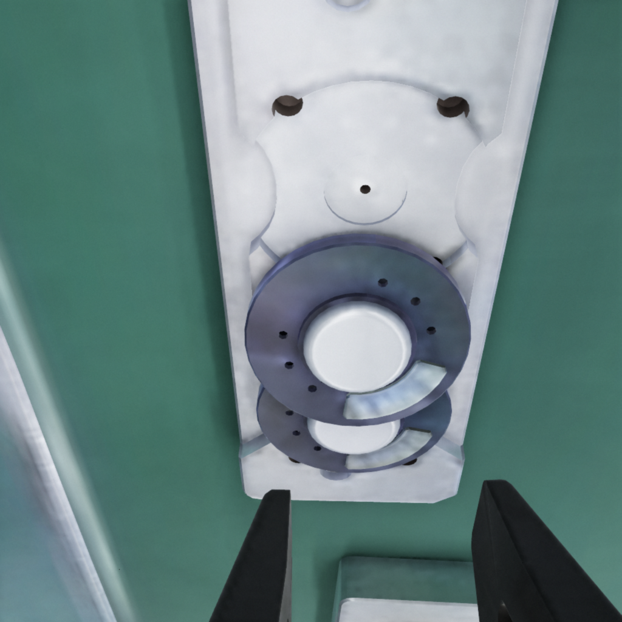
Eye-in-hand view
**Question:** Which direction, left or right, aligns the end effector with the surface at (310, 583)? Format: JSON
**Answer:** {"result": "left"}

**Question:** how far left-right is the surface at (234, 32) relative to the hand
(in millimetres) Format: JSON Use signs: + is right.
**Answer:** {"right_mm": -20}

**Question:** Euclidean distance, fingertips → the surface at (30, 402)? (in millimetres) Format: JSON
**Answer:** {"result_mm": 97}

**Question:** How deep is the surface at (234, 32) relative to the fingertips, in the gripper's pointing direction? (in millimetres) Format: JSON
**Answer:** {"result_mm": 32}

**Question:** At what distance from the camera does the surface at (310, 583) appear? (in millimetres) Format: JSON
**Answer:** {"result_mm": 218}

